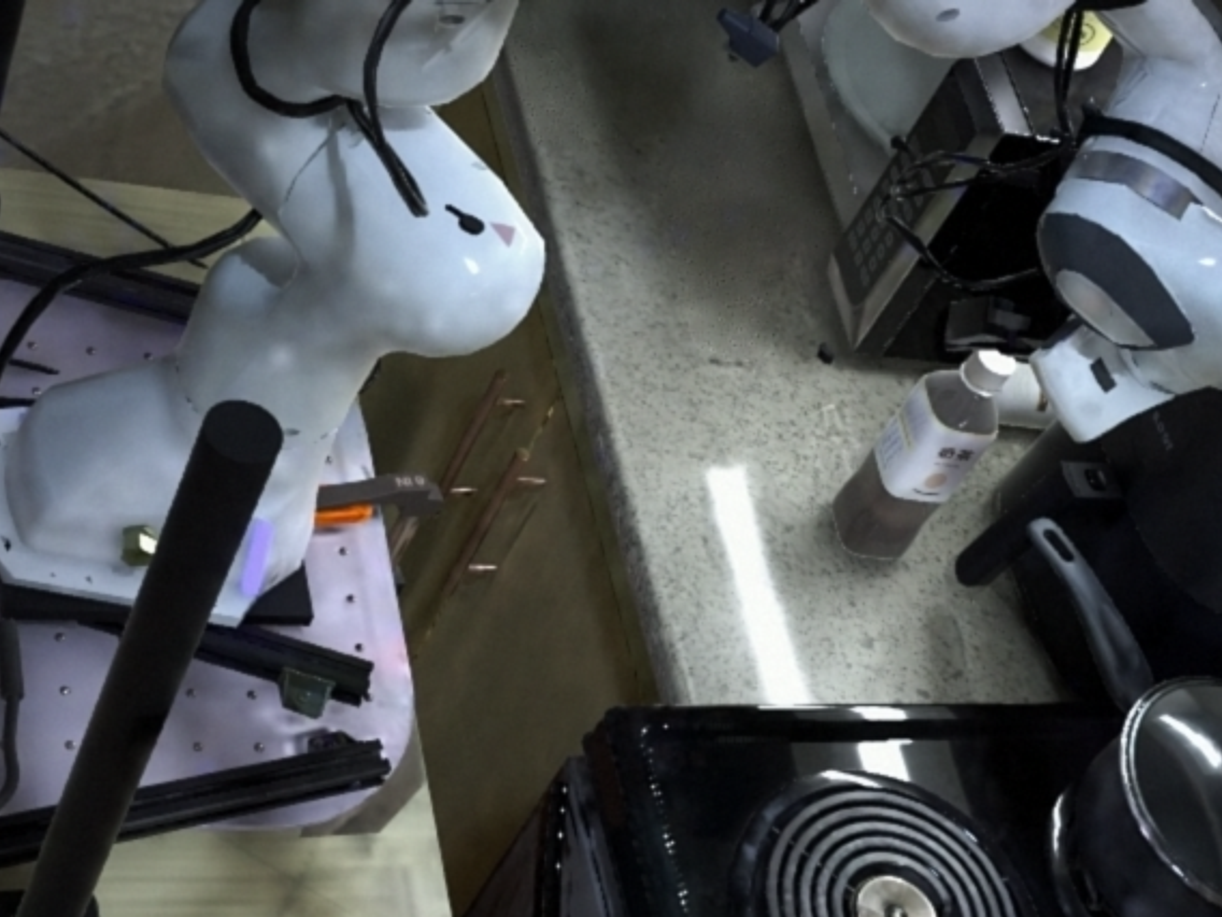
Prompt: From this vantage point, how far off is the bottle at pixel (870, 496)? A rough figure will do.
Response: about 176 cm

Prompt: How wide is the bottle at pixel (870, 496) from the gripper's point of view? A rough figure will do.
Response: about 7 cm

